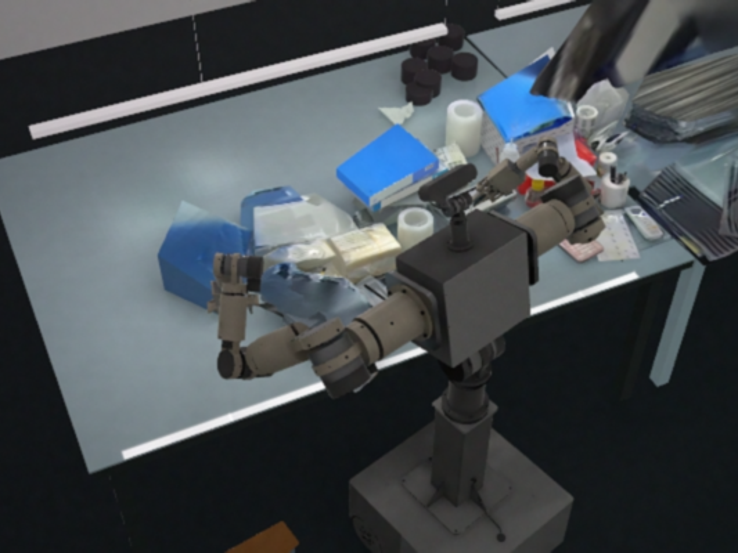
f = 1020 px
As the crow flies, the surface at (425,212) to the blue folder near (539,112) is 2.0 ft.
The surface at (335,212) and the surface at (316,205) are 0.2 ft apart.
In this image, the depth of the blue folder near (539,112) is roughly 11.5 ft.
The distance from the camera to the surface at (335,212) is 10.8 ft.
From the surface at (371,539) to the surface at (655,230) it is 4.5 ft.
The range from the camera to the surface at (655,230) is 10.9 ft.
